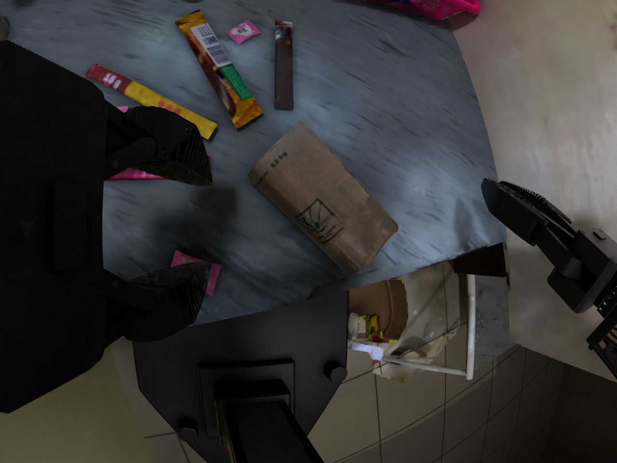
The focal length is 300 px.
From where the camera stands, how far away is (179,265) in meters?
0.177

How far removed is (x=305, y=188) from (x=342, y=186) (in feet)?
0.115

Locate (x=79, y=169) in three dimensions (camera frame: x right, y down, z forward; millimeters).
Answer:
(-59, -16, 61)

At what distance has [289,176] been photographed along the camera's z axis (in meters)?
0.253

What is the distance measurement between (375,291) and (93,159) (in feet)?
3.873

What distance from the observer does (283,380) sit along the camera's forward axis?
71.4cm

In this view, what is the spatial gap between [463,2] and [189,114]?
431 mm

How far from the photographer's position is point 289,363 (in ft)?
2.368

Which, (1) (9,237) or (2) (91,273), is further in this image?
(2) (91,273)

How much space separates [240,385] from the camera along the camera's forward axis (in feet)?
2.158

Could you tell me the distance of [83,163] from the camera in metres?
0.062

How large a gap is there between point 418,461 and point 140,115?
1873mm

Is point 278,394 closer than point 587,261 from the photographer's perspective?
No

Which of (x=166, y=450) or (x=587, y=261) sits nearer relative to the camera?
(x=587, y=261)

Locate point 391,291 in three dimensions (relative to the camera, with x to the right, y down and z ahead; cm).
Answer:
(33.3, 24.0, 117.1)

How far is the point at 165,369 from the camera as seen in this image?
2.101ft

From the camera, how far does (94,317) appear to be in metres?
0.067
